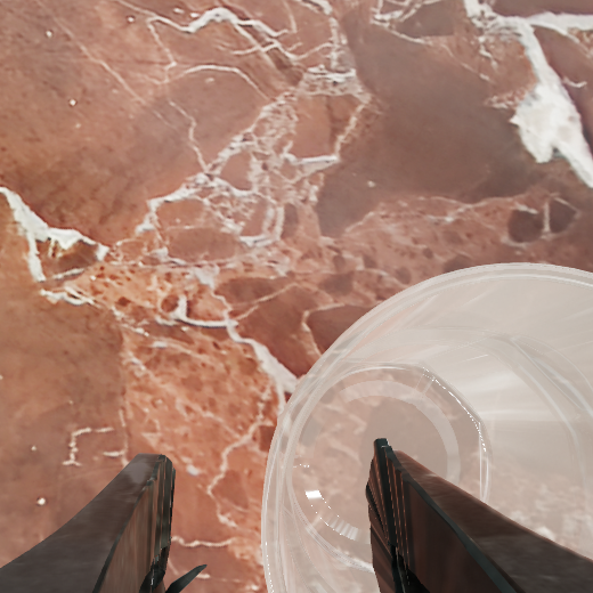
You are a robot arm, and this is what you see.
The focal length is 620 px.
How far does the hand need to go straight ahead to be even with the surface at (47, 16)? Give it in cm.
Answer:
Roughly 14.0 centimeters ahead of the tips.
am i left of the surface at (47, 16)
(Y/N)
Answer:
N.
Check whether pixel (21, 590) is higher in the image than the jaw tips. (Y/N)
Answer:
N.
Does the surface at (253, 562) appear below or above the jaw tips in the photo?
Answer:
In the photo, the surface at (253, 562) is below the jaw tips.
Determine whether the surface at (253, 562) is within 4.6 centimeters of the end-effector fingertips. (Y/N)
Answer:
N.
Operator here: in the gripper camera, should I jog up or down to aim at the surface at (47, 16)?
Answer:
Up, toward the surface at (47, 16).
